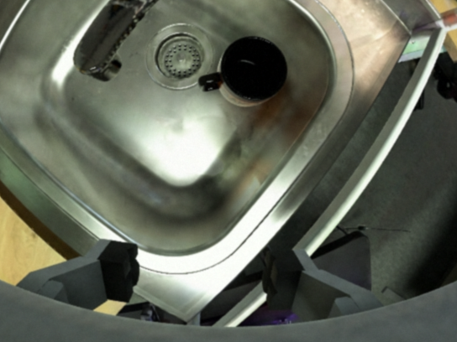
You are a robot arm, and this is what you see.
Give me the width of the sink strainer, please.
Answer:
About 8.1 cm
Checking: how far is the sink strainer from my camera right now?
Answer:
About 41.3 cm
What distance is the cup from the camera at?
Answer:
About 38.8 cm
